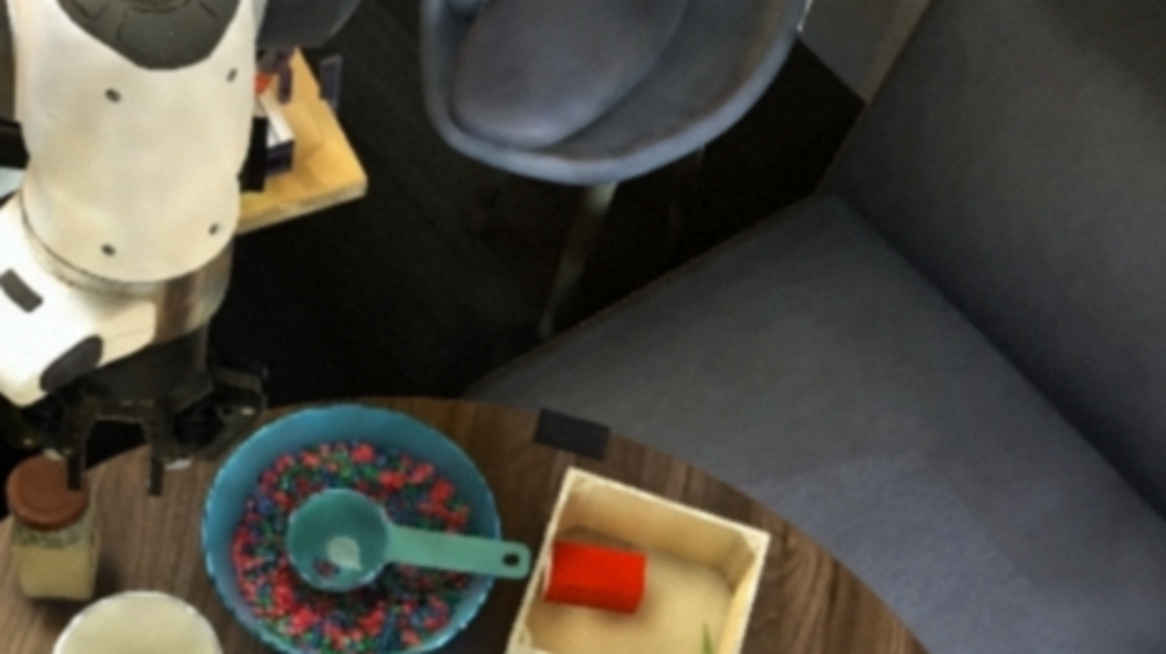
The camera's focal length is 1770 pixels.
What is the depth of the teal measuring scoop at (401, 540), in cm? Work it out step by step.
Actual size ≈ 12.7 cm
Edge pixels: (285, 540), (499, 540)
Size in the image = 499 − 285 = 214 px
Distance = focal length × actual size / size in the image = 1770 × 12.7 / 214 = 105.0 cm
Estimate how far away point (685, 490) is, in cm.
117.2
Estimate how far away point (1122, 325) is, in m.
1.925
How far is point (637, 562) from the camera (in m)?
1.103
